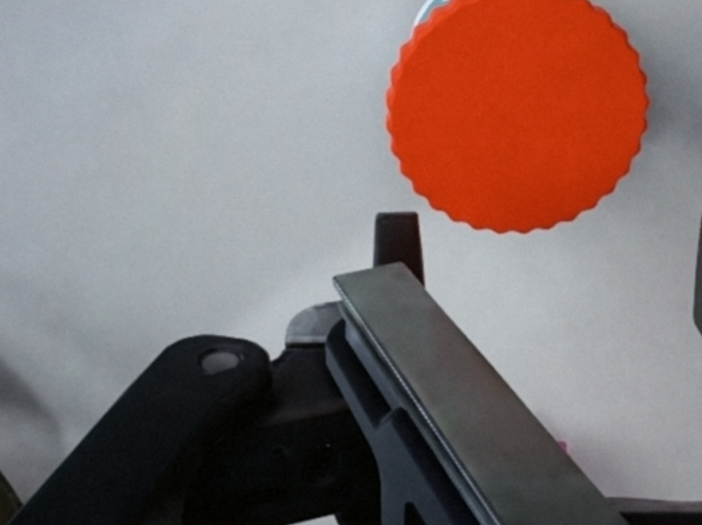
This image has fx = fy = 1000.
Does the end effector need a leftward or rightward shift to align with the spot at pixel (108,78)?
Left, that's it.

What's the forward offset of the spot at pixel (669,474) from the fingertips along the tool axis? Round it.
Approx. 0.09 m.

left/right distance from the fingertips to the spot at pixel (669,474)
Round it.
Around 0.05 m right.

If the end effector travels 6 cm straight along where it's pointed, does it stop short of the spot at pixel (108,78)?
Yes

